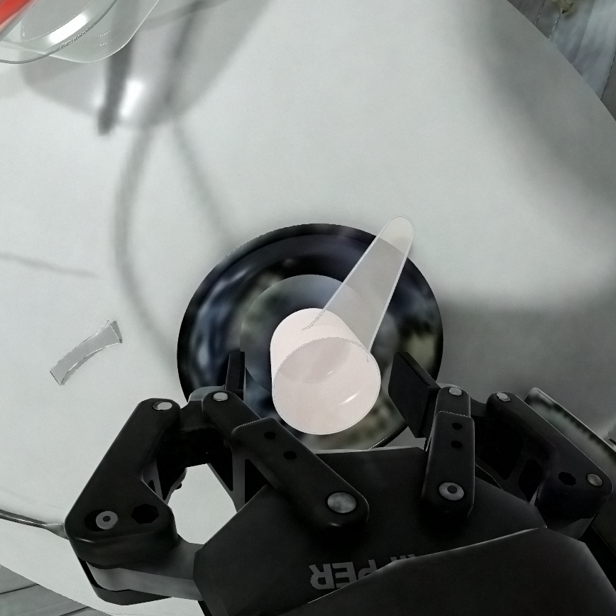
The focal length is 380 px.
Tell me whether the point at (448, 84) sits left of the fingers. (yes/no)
no
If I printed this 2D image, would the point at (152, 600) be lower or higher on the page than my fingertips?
lower
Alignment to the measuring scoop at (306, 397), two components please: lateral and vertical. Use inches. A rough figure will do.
0 left, 1 down
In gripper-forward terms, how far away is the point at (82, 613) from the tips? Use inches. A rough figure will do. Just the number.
1
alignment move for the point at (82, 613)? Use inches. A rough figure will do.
8 left, 13 down
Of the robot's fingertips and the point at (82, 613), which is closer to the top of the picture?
the robot's fingertips
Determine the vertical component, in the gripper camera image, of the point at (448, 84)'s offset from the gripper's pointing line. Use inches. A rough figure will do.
6 up
